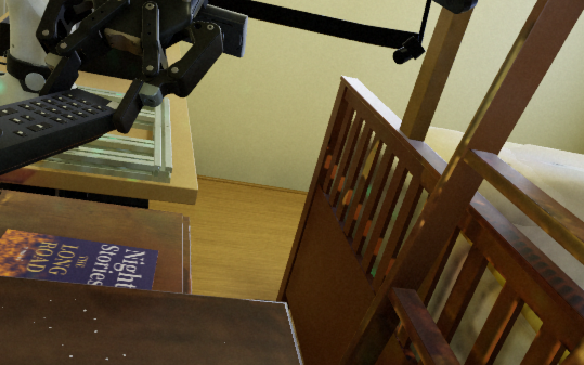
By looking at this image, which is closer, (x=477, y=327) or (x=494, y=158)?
(x=494, y=158)

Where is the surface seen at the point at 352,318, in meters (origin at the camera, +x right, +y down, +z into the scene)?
(0.155, 0.349, 1.351)

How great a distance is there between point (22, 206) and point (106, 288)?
0.600 meters

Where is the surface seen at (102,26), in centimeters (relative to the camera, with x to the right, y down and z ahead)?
(-14.7, -12.1, 41.1)

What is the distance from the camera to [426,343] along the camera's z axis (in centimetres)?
84.0

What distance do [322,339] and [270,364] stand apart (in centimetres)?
132.4

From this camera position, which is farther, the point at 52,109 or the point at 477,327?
the point at 477,327

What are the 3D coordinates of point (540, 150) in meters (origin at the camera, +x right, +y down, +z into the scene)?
(0.797, -0.104, 1.711)

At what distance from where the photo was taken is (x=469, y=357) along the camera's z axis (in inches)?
34.90

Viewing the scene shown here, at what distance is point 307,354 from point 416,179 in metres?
0.764

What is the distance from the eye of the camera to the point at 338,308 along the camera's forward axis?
4.763ft

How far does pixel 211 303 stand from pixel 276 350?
0.047 meters

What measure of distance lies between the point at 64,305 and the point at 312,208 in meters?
1.553

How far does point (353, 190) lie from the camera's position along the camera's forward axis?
1.570m

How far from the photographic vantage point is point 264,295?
83.46 inches

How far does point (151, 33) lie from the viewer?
15.78 inches

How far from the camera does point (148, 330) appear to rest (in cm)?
26.4

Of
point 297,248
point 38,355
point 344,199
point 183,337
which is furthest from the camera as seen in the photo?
point 297,248

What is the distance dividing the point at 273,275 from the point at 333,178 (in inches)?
28.72

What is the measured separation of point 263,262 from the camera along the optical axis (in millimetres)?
2334

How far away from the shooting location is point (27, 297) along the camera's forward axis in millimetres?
263

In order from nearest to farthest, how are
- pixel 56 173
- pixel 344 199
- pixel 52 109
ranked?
pixel 52 109 → pixel 56 173 → pixel 344 199
